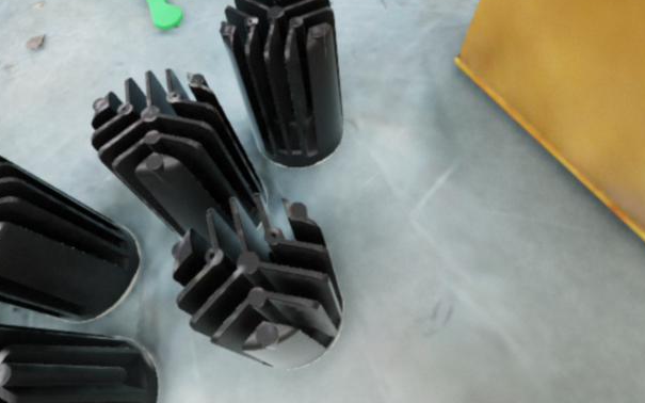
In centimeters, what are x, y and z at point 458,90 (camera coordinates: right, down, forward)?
(7.7, -6.3, 21.6)

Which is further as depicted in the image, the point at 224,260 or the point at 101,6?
the point at 101,6

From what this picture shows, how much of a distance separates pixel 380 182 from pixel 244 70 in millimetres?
85

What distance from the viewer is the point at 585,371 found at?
15.4 cm

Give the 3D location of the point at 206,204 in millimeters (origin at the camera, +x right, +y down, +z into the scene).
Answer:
(-44, 1, 144)

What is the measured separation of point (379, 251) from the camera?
18.0cm

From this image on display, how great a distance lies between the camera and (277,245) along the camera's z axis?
10.5 centimetres

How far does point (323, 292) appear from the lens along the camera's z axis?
0.115m

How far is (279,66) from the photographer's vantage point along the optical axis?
0.498 ft

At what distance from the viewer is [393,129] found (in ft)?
0.681

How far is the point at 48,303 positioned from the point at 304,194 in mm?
117

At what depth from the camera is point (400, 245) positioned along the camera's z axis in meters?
0.180

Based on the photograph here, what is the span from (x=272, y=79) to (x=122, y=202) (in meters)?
0.113

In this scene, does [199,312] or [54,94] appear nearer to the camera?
[199,312]

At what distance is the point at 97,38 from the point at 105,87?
0.151 ft

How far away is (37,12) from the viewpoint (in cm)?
26.9

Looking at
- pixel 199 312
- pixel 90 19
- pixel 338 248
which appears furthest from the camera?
pixel 90 19
